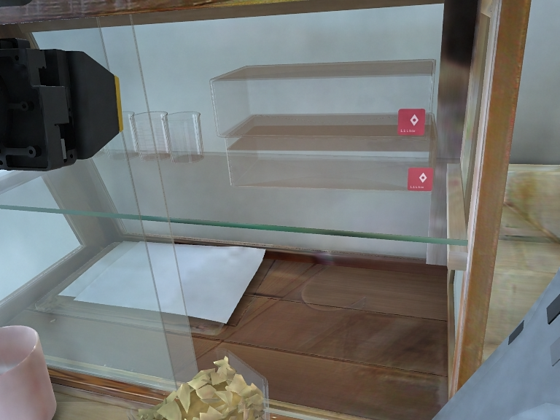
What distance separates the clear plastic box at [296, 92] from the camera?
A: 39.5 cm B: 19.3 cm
A: 39.5 cm
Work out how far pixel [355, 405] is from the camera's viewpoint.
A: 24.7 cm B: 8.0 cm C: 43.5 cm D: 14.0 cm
C: 43.5 cm
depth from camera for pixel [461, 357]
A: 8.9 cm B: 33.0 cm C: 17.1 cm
B: 33.0 cm
